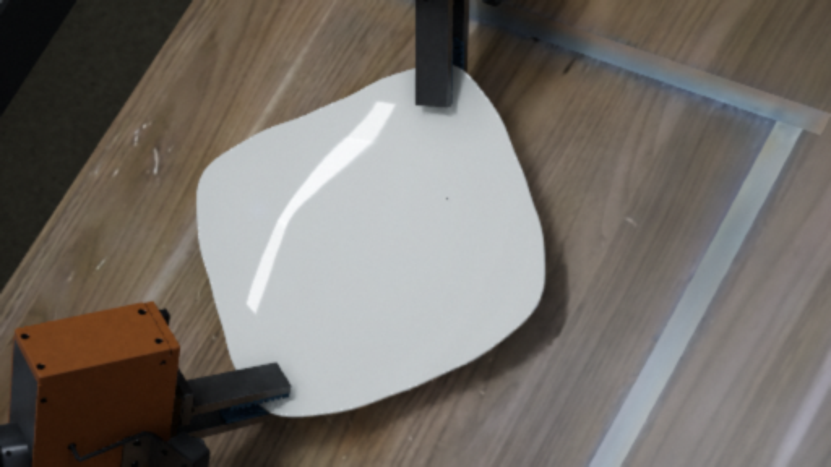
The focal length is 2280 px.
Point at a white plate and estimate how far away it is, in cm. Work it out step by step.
Location: (335, 289)
Edges: (216, 306), (527, 181)
Span in the image = sqrt((527 - 216)^2 + (306 - 181)^2) = 335 px
True span: about 21.7 cm
Distance = focal length * true span / span in the image = 2280 * 21.7 / 335 = 147.7 cm
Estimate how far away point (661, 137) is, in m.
1.450
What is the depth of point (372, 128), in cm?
149.4
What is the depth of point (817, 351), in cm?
134.5
